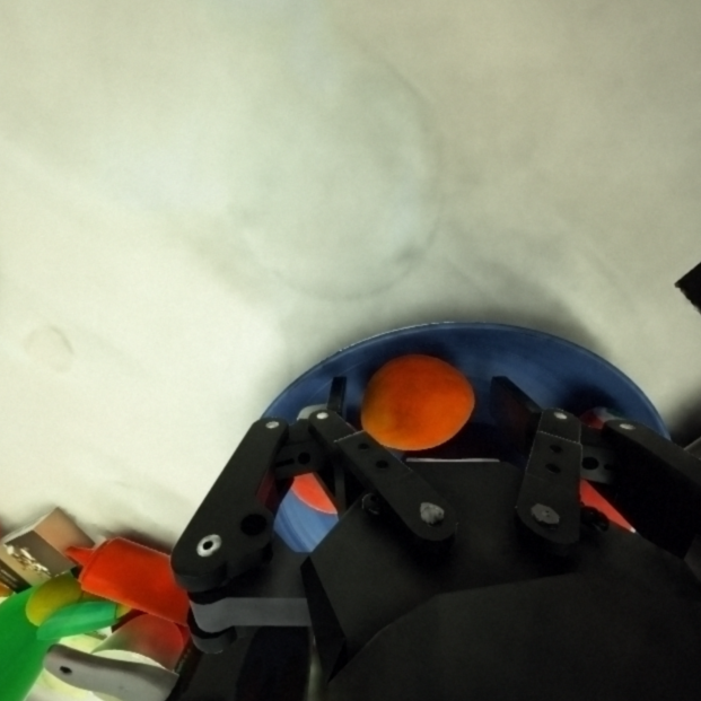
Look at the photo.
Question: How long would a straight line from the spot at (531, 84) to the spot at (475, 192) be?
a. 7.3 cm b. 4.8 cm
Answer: b

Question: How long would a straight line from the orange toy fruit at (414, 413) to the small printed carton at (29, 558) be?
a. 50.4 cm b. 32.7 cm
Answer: b

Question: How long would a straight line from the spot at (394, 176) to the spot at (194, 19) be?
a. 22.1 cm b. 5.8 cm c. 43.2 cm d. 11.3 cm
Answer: d

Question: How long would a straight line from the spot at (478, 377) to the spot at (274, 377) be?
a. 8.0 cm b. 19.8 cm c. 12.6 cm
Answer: c

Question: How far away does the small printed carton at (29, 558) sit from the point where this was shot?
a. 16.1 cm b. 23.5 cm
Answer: b

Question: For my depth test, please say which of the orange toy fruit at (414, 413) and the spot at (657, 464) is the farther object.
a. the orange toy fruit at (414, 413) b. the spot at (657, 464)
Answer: a

